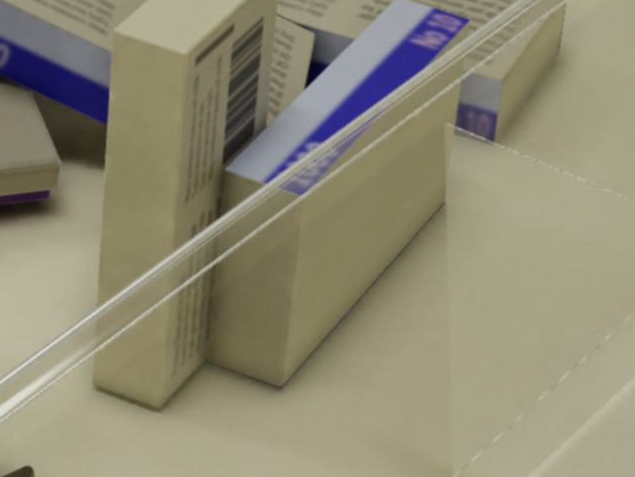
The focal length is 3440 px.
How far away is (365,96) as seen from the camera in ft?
1.483

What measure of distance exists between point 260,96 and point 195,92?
0.022 metres

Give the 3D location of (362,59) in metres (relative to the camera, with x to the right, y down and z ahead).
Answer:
(0.006, -0.024, 0.460)

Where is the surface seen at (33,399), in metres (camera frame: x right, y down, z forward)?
(-0.028, 0.016, 0.336)

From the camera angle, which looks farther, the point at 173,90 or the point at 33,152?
the point at 33,152

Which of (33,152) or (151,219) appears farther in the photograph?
(33,152)

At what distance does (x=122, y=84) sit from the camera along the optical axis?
16.48 inches

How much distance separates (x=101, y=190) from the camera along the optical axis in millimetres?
484

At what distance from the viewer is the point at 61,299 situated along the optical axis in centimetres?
46.1

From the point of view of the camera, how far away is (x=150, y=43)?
0.414 meters

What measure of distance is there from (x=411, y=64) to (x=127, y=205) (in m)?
0.052

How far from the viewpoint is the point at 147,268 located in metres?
0.431

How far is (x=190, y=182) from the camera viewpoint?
42.7 cm

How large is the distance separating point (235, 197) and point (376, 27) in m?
0.044

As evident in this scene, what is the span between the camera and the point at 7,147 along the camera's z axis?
1.544ft

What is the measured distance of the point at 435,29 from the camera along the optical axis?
0.469 m

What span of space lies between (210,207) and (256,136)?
0.013m

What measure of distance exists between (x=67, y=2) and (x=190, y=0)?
0.196 ft

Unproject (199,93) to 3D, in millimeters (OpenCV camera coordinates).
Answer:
(-14, -18, 420)
